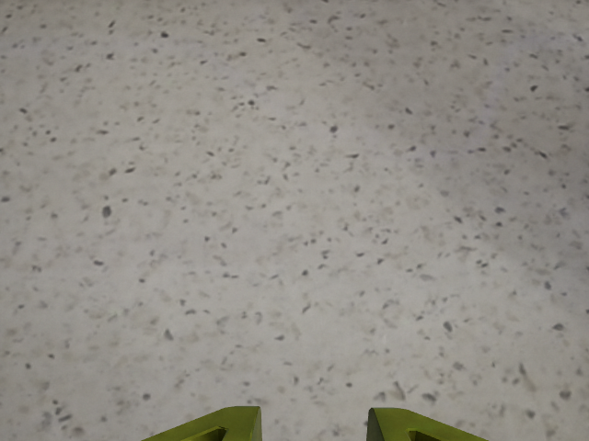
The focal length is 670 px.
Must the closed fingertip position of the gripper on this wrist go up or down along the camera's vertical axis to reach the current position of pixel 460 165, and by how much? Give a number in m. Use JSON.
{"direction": "up", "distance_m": 0.051}

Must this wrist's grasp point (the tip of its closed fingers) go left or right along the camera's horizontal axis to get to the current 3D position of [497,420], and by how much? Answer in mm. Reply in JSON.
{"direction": "right", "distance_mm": 58}

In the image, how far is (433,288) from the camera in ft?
0.748

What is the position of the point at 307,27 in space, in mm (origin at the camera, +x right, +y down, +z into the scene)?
(6, -91, 316)

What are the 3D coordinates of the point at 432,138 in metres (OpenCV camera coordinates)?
(0.056, -0.033, 0.272)

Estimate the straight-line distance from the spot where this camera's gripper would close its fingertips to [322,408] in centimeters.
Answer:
11.0

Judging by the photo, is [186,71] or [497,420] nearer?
[497,420]

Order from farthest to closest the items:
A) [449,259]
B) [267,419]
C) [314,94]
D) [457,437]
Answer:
[314,94]
[449,259]
[267,419]
[457,437]

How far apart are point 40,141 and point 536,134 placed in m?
0.200

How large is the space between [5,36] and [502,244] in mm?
235

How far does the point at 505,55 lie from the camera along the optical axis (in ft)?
1.006

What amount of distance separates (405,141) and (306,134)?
1.57 inches

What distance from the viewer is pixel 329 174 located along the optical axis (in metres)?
0.259

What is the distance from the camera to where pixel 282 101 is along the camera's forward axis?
284mm

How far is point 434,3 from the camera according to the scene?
331 millimetres

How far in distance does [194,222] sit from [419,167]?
8.9cm

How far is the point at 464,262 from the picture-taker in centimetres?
23.5

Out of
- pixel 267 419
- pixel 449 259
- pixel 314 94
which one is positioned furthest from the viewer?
pixel 314 94

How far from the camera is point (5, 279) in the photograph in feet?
0.742

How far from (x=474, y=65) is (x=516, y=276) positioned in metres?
0.113

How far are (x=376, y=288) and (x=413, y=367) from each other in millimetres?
31

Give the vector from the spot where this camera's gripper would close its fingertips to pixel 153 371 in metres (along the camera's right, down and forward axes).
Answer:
(-0.045, 0.016, 0.112)

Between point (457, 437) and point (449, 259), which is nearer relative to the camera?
point (457, 437)

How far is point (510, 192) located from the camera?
10.05 inches

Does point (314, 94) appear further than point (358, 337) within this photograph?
Yes

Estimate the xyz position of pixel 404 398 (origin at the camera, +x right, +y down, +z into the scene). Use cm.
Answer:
(3.3, 5.4, 20.3)

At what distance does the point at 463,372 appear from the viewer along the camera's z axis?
20.9 cm
